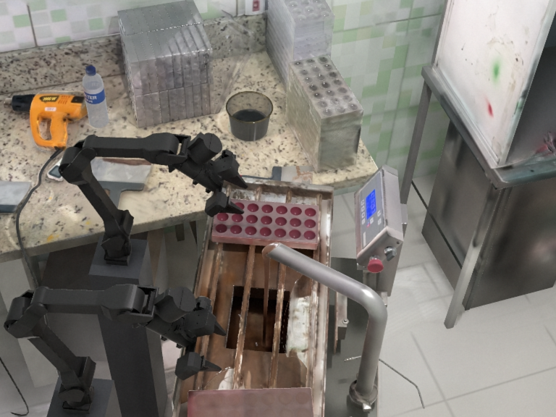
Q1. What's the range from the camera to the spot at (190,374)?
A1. 1.78 m

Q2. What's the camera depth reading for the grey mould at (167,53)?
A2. 2.58 m

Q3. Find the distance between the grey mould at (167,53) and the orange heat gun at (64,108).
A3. 0.41 m

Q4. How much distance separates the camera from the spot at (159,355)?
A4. 2.86 m

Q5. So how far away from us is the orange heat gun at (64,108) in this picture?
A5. 2.72 m

